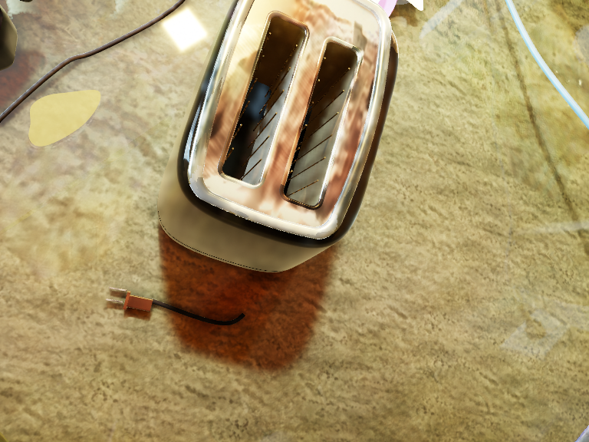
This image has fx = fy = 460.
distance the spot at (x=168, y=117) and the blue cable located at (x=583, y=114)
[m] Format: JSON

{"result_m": 0.509}

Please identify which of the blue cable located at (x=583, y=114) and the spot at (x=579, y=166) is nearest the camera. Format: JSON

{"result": "blue cable located at (x=583, y=114)"}

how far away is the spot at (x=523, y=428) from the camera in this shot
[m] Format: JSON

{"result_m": 0.600}

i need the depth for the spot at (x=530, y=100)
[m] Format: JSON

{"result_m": 0.653}

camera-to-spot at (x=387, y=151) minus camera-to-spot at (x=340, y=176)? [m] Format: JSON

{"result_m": 0.219}

